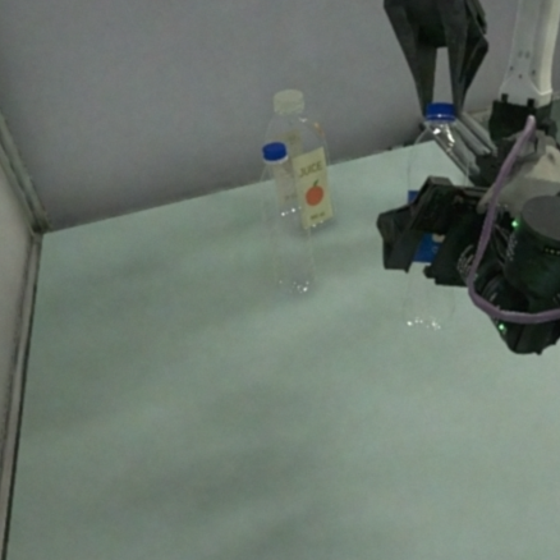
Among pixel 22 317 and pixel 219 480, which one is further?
pixel 22 317

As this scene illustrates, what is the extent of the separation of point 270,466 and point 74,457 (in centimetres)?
23.1

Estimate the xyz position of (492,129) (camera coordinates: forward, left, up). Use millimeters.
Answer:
(992, -305, 215)

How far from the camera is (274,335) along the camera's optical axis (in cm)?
93.0

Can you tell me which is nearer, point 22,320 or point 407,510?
point 407,510

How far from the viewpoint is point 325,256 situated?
1046 mm

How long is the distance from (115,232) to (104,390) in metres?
0.364

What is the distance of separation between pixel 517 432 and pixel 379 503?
0.557 feet

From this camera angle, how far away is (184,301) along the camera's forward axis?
1.016m

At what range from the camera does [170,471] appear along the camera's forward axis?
78.8 cm

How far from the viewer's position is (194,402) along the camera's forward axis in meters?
0.862

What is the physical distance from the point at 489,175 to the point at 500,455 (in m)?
0.518

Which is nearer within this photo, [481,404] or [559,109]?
[481,404]

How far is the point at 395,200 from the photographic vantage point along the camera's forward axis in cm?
113.3

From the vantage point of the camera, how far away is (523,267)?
0.519 metres

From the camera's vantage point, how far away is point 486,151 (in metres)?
1.209

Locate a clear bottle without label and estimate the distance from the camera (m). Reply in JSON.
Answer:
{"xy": [288, 228], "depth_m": 0.914}

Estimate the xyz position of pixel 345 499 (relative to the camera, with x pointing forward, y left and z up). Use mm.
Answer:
(724, -67, -223)
